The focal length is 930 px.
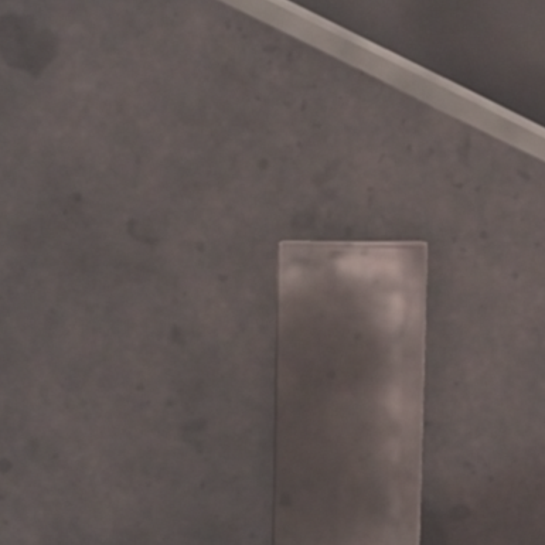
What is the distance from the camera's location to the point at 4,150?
0.457 ft

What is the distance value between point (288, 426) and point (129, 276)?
48mm

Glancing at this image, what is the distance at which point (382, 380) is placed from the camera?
98 millimetres

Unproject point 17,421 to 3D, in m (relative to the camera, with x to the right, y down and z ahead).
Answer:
(-0.038, 0.022, 0.140)

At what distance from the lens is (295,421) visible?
0.325 feet

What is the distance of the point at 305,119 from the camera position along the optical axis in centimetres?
13.5

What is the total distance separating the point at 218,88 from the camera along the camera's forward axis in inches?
5.36

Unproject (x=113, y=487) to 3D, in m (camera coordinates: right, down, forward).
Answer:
(-0.023, 0.032, 0.139)

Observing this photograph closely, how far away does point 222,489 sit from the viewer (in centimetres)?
13.7

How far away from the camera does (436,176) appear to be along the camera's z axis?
0.133m

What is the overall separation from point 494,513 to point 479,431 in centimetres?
1.2

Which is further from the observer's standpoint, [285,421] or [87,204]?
[87,204]

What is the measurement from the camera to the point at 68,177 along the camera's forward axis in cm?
13.8

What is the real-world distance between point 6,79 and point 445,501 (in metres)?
0.089

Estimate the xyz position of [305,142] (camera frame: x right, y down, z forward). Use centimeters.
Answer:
(0.5, -1.9, 13.5)

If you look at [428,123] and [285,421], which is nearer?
[285,421]

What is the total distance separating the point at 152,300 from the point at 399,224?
0.038 meters

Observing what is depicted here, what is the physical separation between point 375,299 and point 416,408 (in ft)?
0.041

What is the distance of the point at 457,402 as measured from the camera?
13.4 centimetres
